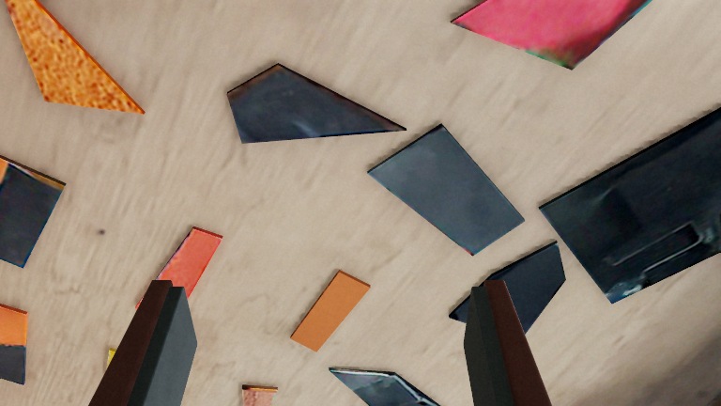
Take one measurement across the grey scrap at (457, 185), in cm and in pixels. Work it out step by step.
Real size ~ 3.2 cm
Edges: (422, 216), (479, 167)
Size in the image = sqrt((479 - 422)**2 + (216 - 167)**2) = 75 px
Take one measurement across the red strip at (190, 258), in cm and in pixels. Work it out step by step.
Real size ~ 1.5 cm
Edges: (176, 250), (205, 267)
Size in the image = sqrt((205 - 176)**2 + (267 - 250)**2) = 34 px
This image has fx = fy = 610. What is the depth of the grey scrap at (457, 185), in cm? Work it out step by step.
Depth = focal length * real size / size in the image = 610 * 3.2 / 75 = 26.0 cm
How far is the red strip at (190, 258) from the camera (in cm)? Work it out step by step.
Depth = focal length * real size / size in the image = 610 * 1.5 / 34 = 26.9 cm
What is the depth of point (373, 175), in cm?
24.3
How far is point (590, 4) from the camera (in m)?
0.20
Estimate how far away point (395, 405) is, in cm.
33.1
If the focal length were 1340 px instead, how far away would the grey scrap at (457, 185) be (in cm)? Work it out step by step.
Depth = focal length * real size / size in the image = 1340 * 3.2 / 75 = 57.2 cm
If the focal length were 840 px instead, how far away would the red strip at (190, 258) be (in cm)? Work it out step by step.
Depth = focal length * real size / size in the image = 840 * 1.5 / 34 = 37.1 cm
